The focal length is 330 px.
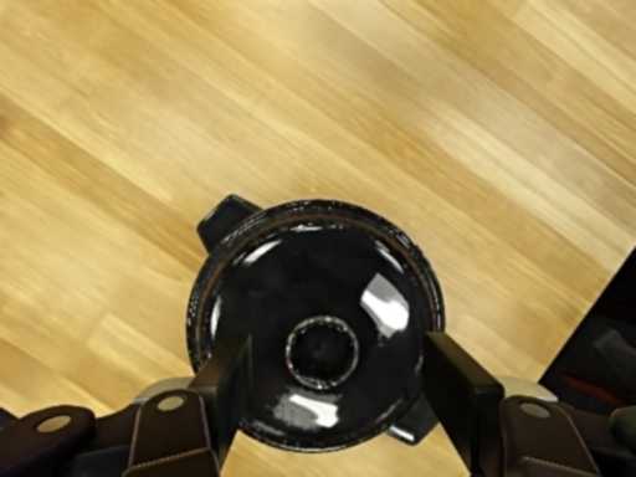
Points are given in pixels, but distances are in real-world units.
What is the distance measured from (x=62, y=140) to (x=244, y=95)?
0.121m

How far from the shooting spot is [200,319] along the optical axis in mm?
144

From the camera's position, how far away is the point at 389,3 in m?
0.215

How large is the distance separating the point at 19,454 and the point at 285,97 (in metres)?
0.209

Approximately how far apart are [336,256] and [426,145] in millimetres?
123

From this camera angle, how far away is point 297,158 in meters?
0.218

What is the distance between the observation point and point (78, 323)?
0.219 metres

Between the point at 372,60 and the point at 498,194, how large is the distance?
123 mm

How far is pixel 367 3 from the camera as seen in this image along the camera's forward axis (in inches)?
8.45

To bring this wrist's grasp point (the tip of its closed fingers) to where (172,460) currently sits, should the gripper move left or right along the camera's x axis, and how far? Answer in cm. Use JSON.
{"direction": "left", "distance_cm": 2.6}

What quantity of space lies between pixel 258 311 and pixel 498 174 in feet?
0.603

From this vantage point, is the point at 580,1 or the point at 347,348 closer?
the point at 347,348

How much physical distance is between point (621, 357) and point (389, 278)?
197mm

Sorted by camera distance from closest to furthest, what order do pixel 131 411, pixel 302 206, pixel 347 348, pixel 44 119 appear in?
1. pixel 131 411
2. pixel 347 348
3. pixel 302 206
4. pixel 44 119

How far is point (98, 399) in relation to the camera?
0.221 m

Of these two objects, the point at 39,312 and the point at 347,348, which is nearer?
the point at 347,348

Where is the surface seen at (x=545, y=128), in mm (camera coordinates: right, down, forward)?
(153, -74, 221)

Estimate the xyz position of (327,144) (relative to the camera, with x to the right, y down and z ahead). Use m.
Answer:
(0.006, -0.062, 0.218)

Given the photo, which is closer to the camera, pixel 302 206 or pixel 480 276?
pixel 302 206

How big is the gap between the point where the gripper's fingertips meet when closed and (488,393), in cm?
5.2

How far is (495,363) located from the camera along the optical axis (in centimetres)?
22.7

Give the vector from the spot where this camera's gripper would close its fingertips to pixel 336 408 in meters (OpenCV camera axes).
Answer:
(0.001, 0.033, 0.031)

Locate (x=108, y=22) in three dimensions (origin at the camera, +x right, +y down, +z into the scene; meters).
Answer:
(-0.135, -0.139, 0.211)

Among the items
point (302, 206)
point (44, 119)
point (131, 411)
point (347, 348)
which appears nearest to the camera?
point (131, 411)

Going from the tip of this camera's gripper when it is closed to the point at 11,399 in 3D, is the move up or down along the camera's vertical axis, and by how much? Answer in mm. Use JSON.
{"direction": "down", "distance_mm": 66}

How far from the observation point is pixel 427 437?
0.228 metres

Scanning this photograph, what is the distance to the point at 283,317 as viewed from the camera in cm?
14.1
